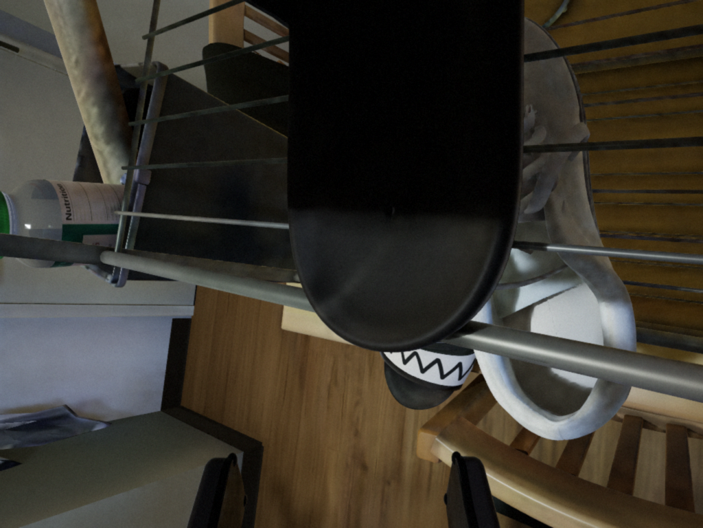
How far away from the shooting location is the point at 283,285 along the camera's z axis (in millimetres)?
199

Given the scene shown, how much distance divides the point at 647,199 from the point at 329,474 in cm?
145.9

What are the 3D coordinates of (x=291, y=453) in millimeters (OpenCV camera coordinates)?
(-239, 753, 1695)

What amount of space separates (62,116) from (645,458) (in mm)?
2177

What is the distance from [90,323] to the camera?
177.2 cm

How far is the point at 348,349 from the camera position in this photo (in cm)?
158.4

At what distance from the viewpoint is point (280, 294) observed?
0.196 metres

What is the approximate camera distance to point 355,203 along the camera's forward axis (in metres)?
0.156

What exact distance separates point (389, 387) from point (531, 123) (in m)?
0.454

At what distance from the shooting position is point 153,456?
1.576m

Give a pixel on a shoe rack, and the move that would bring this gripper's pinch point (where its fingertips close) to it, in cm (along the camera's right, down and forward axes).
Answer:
(274, 292), offset (-3.4, -3.8, 9.0)

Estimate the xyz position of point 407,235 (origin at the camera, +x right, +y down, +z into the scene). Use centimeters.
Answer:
(1.9, -1.0, 14.2)

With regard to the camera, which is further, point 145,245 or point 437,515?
point 437,515

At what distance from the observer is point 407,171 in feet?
0.474

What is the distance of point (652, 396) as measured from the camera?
449 millimetres

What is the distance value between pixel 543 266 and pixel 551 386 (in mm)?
79

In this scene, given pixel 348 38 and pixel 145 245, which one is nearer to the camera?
pixel 348 38

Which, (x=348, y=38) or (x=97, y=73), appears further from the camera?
(x=97, y=73)
